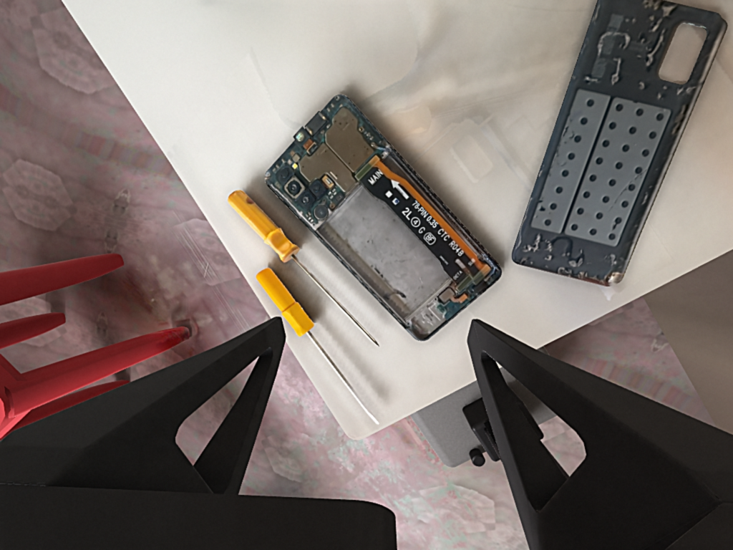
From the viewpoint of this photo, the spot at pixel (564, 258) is 15 centimetres away.
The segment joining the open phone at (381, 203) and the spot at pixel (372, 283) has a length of 5 centimetres.
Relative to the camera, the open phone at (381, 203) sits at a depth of 15 centimetres.
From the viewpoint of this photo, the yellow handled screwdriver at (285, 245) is 15 centimetres away.
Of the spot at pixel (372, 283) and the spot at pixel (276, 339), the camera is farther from the spot at pixel (372, 283).
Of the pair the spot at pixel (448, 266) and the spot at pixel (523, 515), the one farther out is the spot at pixel (448, 266).
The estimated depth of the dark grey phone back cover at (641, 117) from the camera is 14 centimetres.
